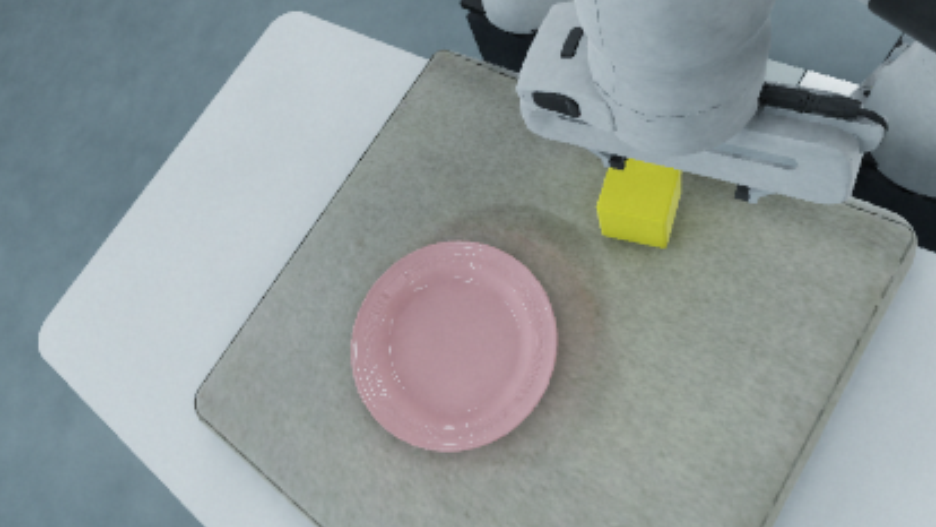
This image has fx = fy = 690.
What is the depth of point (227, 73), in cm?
207.8
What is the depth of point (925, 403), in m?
0.562
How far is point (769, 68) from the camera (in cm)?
147.4
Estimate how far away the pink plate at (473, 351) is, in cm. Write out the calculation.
True size ≈ 19.8 cm
Opposite edges: (453, 242), (453, 451)
Apparent size = 451 − 242 = 209 px
Depth = focal length × true size ÷ apparent size = 690 × 19.8 ÷ 209 = 65.4 cm
